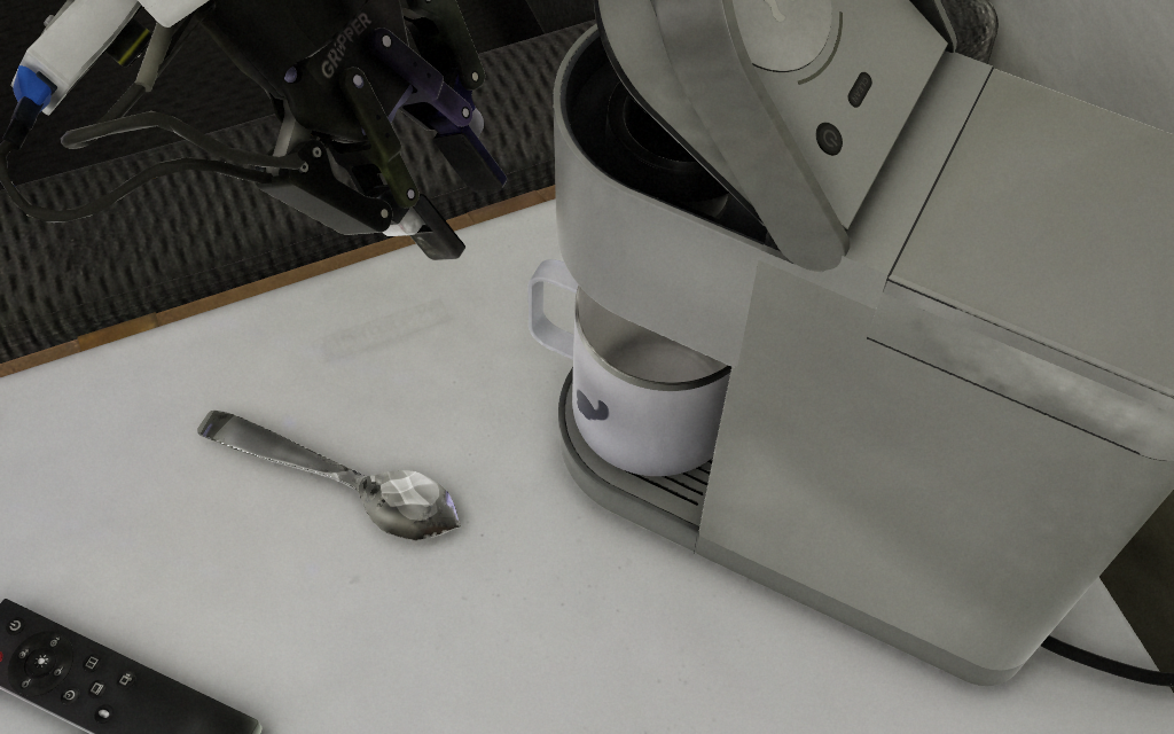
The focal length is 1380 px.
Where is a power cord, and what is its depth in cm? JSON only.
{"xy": [1142, 673], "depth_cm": 68.0}
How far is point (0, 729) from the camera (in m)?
0.680
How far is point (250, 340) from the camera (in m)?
0.798
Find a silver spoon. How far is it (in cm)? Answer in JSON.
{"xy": [392, 498], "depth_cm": 74.5}
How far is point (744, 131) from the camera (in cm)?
44.5
